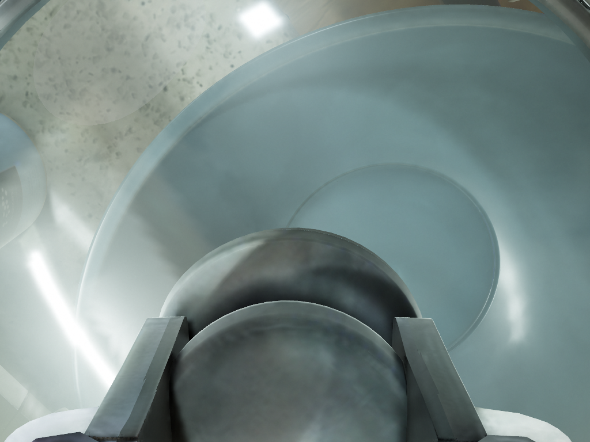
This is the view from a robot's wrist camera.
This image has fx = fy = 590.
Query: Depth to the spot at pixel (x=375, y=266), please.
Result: 0.113 meters
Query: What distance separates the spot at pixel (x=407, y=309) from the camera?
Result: 0.114 meters
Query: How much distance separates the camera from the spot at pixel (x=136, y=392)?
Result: 0.085 meters
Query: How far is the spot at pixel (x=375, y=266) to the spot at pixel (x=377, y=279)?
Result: 0.003 meters
